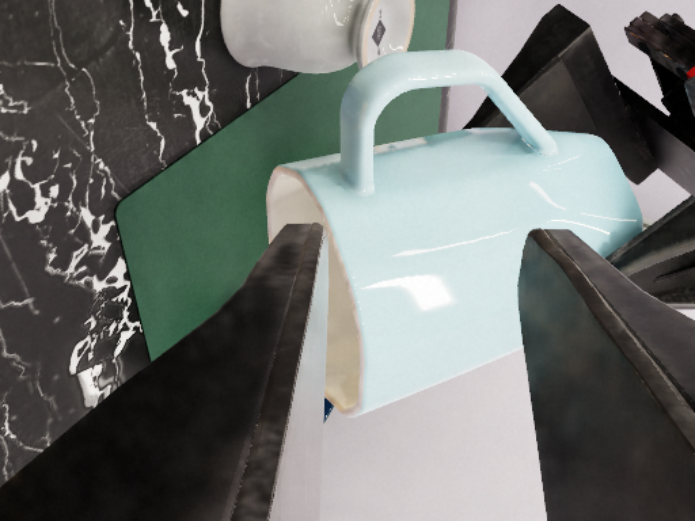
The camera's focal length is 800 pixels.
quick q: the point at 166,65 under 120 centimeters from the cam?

Yes.

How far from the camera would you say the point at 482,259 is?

23.6 centimeters.

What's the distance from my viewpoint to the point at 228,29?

49.9 centimeters.

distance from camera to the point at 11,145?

39.3 centimeters.

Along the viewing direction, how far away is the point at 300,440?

7.7 centimeters.

